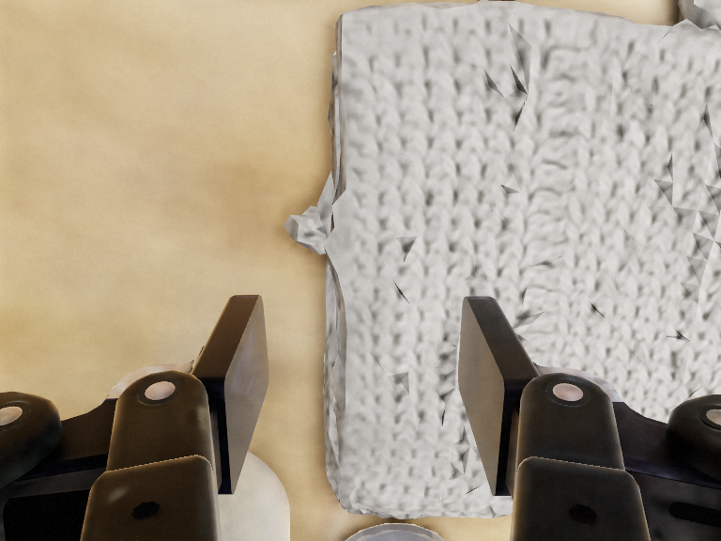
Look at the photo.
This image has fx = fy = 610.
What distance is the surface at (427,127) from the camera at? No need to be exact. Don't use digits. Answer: fifteen centimetres
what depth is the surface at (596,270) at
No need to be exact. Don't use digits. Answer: sixteen centimetres
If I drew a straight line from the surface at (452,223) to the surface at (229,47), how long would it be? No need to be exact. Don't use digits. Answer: seven centimetres
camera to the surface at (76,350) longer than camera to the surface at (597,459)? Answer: yes
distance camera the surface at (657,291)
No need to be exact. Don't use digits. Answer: sixteen centimetres
